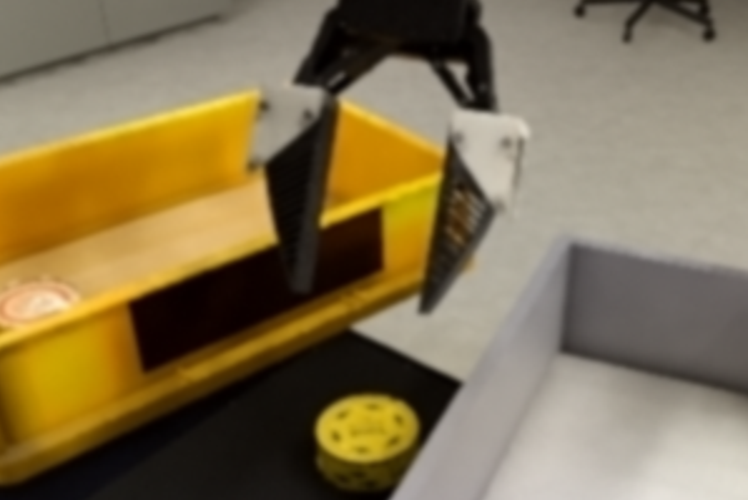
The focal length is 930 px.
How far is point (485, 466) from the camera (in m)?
0.639
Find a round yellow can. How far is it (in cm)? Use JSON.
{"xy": [352, 445], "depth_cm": 65.5}
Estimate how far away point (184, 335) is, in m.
0.711
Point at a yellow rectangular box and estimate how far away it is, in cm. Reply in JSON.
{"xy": [194, 335], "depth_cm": 71.8}
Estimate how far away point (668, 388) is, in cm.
76.2
